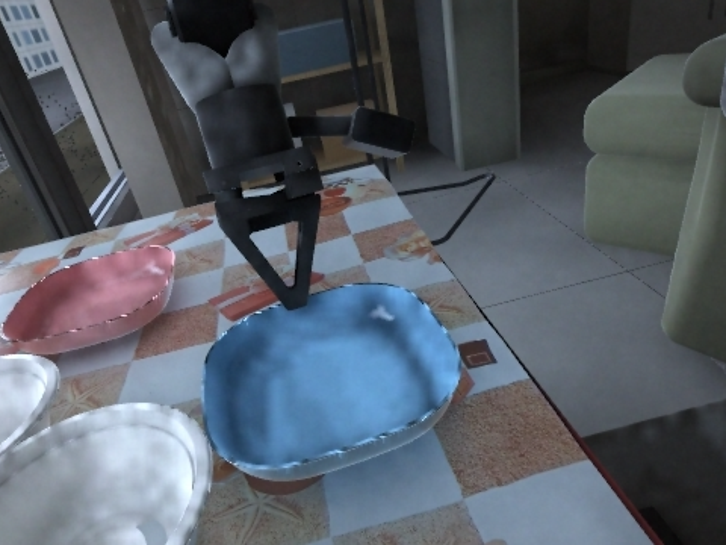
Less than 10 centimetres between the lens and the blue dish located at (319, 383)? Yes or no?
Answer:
No.
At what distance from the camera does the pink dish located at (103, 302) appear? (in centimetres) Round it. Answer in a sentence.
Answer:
The pink dish located at (103, 302) sits about 50 centimetres away.
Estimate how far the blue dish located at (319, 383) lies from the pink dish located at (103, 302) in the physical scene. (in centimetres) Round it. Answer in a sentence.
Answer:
I get 29 centimetres.
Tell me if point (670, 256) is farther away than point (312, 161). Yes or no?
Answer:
Yes.
